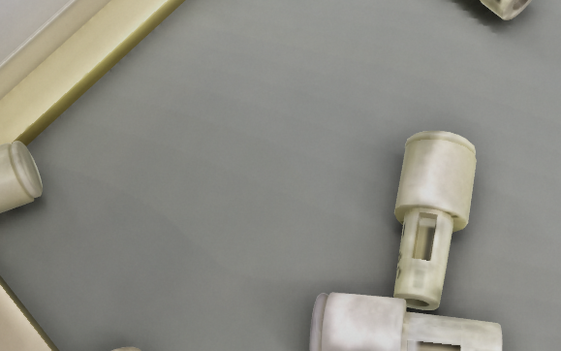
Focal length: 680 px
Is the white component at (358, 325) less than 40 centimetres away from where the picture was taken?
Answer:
yes
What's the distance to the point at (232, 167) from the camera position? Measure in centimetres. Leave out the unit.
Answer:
20.9
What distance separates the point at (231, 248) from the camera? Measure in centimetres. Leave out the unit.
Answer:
19.8
